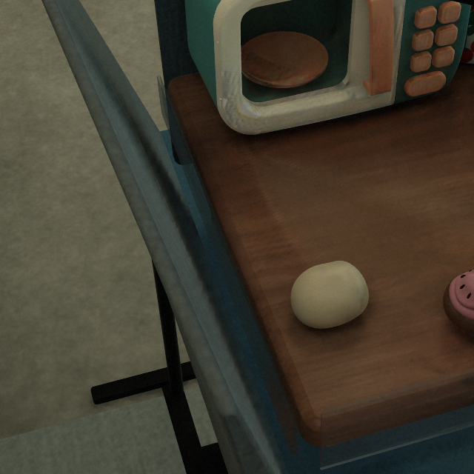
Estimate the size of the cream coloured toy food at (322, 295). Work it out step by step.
Actual span ~ 5.3 cm
Edges: (291, 304), (366, 285)
Span in the image = sqrt((366 - 291)**2 + (304 - 285)**2) = 77 px
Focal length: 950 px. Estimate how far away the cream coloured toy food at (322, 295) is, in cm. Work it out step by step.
Depth = focal length * actual span / span in the image = 950 * 5.3 / 77 = 65.4 cm
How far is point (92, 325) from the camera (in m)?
1.52
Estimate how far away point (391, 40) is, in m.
0.75
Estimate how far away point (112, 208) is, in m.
1.70
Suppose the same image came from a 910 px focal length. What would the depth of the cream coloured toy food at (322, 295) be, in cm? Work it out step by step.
Depth = focal length * actual span / span in the image = 910 * 5.3 / 77 = 62.6 cm
